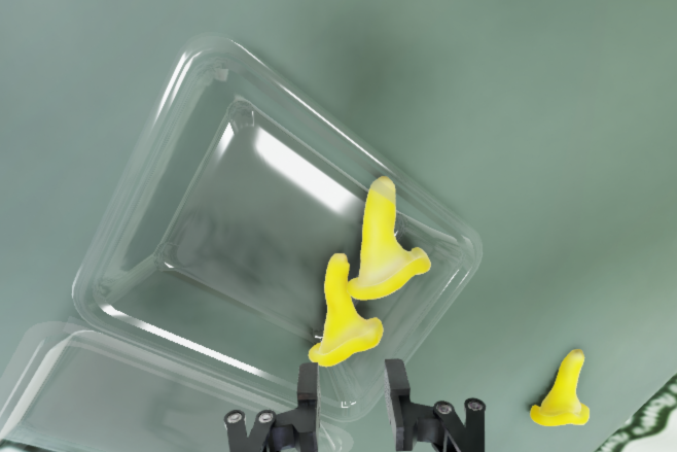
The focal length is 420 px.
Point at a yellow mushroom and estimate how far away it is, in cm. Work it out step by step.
Position in the image: (377, 279)
Edges: (362, 243), (428, 259)
Span in the image = √((428 - 362)² + (259 - 243)²) = 68 px
Actual span ≈ 3.6 cm
Distance = focal length · actual span / span in the image = 420 · 3.6 / 68 = 22.2 cm
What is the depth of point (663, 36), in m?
0.225
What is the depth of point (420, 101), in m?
0.209
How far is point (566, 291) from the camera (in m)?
0.291
